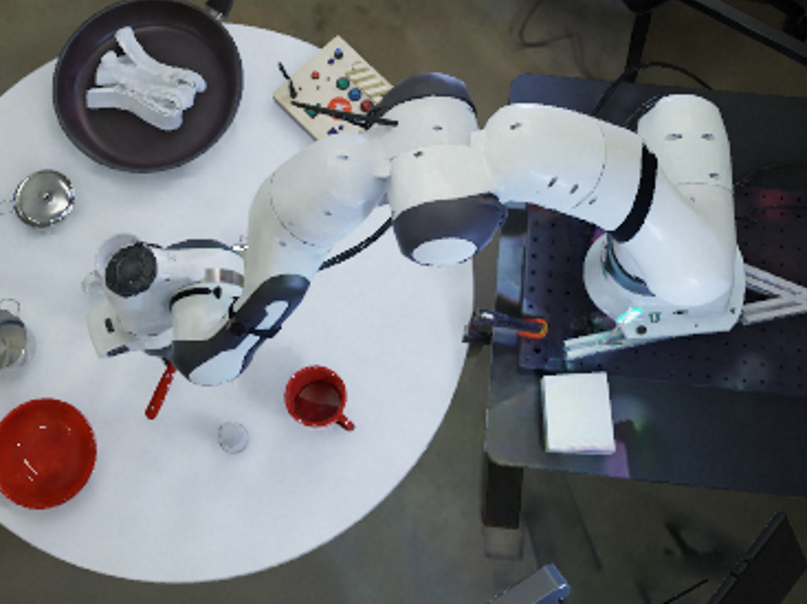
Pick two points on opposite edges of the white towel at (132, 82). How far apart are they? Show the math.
Real span ≈ 15.7 cm
Edges: (101, 62), (181, 114)
Span in the image = √((181 − 101)² + (114 − 62)²) = 95 px
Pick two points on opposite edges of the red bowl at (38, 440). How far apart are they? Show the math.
Real span ≈ 16.5 cm
Edges: (42, 397), (42, 509)
Span in the image = 509 − 397 = 112 px
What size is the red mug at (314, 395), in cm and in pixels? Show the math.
Real span ≈ 10.1 cm
Edges: (308, 366), (323, 430)
Span in the image = √((323 − 308)² + (430 − 366)²) = 66 px
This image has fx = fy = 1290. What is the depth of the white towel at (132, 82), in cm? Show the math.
Depth = focal length × real span ÷ span in the image = 1290 × 15.7 ÷ 95 = 213.2 cm
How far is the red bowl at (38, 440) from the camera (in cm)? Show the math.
Depth = focal length × real span ÷ span in the image = 1290 × 16.5 ÷ 112 = 190.0 cm
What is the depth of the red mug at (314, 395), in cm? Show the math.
Depth = focal length × real span ÷ span in the image = 1290 × 10.1 ÷ 66 = 197.4 cm
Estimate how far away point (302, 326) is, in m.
2.019
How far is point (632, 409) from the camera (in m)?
1.842
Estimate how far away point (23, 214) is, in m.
2.071
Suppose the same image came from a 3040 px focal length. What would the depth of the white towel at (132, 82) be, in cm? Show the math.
Depth = focal length × real span ÷ span in the image = 3040 × 15.7 ÷ 95 = 502.4 cm
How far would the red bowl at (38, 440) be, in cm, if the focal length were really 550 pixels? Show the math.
Depth = focal length × real span ÷ span in the image = 550 × 16.5 ÷ 112 = 81.0 cm
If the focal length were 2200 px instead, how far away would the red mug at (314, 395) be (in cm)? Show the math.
Depth = focal length × real span ÷ span in the image = 2200 × 10.1 ÷ 66 = 336.7 cm
